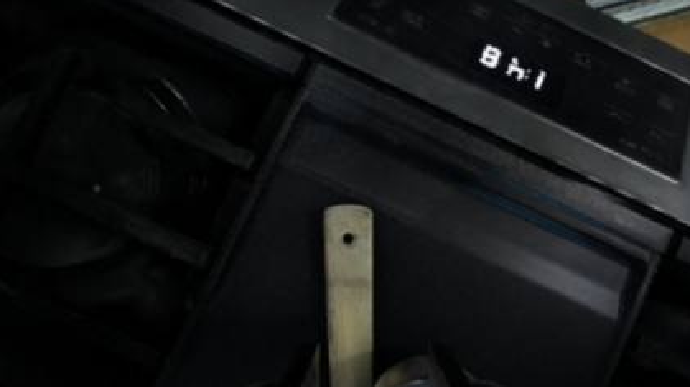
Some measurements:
Query: Tell me the along-axis distance from the gripper's tips to the wooden spatula. (in cm) A rough figure will do.
Result: About 5 cm.
Query: How should I move, left or right, to get my gripper in line with the wooden spatula?
Result: Left!
